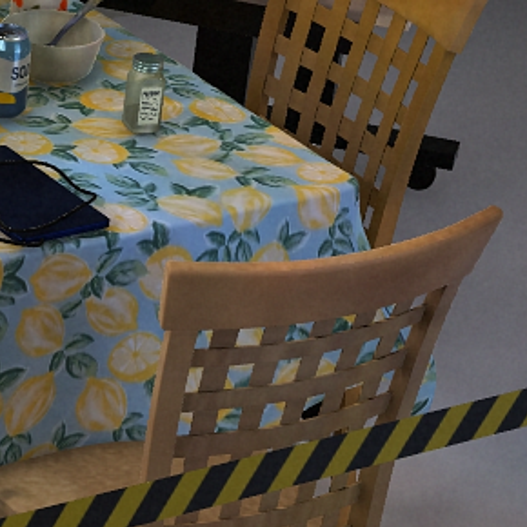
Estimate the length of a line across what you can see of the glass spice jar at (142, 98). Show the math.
True span ≈ 8.3 cm
Edge pixels: (139, 132), (146, 72)
Span in the image = sqrt((146 - 139)^2 + (132 - 72)^2) = 60 px
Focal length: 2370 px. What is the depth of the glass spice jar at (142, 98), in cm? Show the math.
Distance from the camera = focal length * true span / span in the image = 2370 * 8.3 / 60 = 327.9 cm
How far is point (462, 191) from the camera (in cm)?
495.6
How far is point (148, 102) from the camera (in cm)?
318.4
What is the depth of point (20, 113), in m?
3.21
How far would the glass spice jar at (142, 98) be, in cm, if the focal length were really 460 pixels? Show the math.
Distance from the camera = focal length * true span / span in the image = 460 * 8.3 / 60 = 63.6 cm
